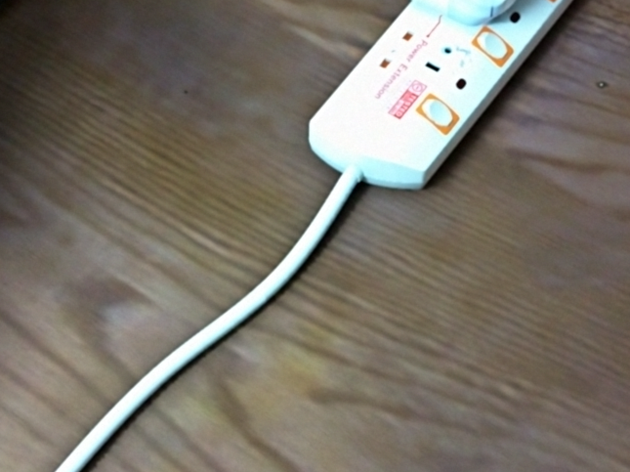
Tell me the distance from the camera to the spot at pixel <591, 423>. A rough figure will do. Approximately 1.2 m.
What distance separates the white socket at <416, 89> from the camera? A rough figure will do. Approximately 1.3 m.
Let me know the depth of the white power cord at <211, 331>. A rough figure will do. Approximately 1.2 m.
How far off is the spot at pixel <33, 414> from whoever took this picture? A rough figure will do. Approximately 1.2 m.
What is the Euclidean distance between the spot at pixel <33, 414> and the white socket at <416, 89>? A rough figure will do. Approximately 0.3 m.
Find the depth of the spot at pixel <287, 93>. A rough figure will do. Approximately 1.3 m.
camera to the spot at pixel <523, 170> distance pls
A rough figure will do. Approximately 1.3 m.
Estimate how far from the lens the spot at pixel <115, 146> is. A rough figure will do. Approximately 1.3 m.
